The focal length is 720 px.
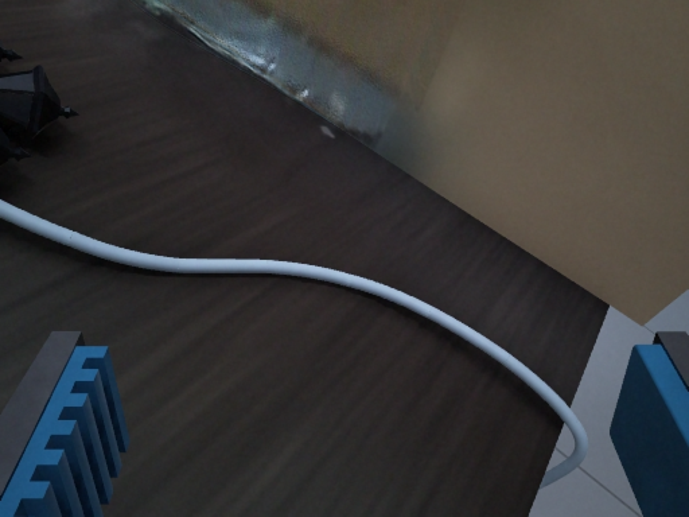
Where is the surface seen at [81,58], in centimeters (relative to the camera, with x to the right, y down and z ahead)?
(-11.6, -8.8, 31.7)

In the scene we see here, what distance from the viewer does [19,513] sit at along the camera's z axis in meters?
0.067

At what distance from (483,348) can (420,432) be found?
0.052m

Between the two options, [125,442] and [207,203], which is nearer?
[125,442]

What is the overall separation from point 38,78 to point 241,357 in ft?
0.393

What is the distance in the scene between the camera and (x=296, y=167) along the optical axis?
333 millimetres

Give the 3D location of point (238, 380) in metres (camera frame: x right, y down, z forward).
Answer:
(-0.033, 0.038, 0.226)

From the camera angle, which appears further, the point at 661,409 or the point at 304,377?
the point at 304,377

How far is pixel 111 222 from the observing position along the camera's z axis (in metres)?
0.251

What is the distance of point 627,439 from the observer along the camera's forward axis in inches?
3.47

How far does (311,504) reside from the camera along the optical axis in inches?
8.09

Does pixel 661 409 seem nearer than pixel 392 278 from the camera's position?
Yes

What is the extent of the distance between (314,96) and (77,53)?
118 mm

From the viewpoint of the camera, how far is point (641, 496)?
3.32 inches

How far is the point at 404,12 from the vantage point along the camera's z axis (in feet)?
1.065

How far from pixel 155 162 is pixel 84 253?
0.213 ft

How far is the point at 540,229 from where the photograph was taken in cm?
36.4

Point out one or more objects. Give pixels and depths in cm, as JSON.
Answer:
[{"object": "white cord", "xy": [577, 432], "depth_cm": 27.7}, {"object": "black lamp", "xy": [38, 109], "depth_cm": 24.6}]
